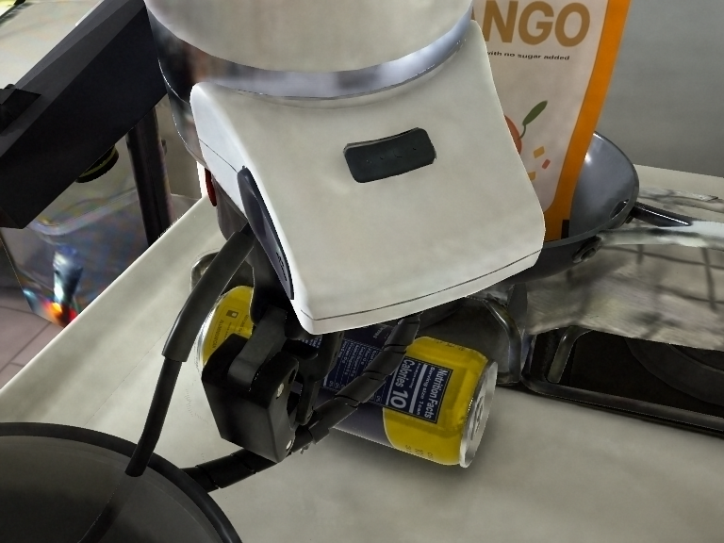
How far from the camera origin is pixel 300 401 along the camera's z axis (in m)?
0.31

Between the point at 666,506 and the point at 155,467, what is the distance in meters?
0.25

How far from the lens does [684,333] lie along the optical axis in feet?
1.34

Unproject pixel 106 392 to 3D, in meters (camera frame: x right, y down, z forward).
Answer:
(-0.142, 0.067, 0.426)

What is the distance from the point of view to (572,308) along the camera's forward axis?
43.4cm

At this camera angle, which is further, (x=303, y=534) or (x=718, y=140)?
(x=718, y=140)

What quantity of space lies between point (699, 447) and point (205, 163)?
1.005ft

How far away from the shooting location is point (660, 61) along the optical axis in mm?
621

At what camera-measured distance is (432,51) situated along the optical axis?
0.19m

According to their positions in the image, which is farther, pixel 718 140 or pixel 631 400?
pixel 718 140

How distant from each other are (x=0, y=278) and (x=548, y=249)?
199.4 centimetres

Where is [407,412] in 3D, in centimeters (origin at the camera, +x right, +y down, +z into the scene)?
(2.1, 6.5, 35.4)

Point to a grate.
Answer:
(518, 352)

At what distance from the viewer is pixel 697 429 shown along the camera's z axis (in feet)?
1.33

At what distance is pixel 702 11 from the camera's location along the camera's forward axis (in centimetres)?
59.2

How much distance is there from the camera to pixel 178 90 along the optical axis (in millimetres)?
201

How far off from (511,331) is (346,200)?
262 mm
